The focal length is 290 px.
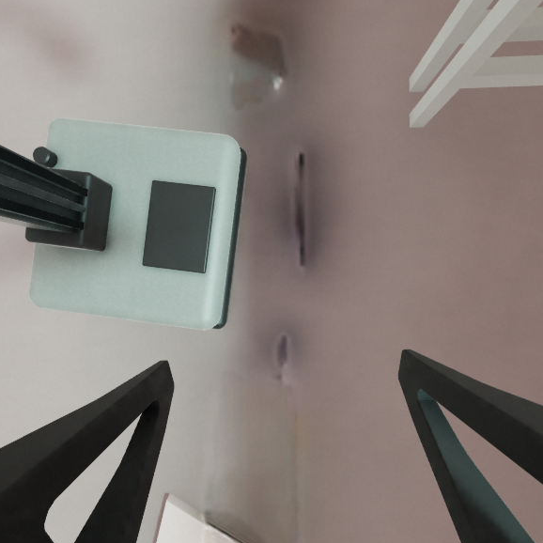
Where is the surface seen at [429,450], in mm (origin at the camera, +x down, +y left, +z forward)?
(58, -51, 92)

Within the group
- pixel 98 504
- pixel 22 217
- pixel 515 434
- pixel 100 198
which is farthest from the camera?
pixel 100 198

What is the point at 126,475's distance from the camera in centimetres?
8.6

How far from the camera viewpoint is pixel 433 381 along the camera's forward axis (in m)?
0.088

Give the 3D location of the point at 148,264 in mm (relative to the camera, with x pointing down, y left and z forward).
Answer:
(-16, 284, 662)

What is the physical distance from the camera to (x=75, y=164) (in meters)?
0.680

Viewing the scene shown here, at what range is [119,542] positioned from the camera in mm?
75

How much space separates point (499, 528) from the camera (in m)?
0.074

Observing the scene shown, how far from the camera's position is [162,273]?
66.8 centimetres

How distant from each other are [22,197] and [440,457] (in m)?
0.610

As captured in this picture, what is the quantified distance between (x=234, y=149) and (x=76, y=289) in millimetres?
496

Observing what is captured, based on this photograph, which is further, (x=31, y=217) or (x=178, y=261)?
(x=178, y=261)

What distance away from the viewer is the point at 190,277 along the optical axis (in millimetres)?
667

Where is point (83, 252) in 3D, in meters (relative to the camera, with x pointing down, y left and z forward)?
(-0.045, 0.445, 0.673)

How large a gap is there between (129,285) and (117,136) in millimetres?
347

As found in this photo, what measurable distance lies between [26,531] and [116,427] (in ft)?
0.088

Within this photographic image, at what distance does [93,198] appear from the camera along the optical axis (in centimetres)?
60.9

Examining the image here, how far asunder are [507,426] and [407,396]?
0.153 ft

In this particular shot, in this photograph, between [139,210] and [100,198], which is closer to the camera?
[100,198]

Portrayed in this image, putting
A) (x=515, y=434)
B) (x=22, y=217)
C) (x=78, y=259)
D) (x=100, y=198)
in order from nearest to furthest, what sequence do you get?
(x=515, y=434) < (x=22, y=217) < (x=100, y=198) < (x=78, y=259)

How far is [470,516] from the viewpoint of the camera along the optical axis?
0.076 m

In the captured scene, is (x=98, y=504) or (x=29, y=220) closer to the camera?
(x=98, y=504)

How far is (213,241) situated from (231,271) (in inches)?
4.77
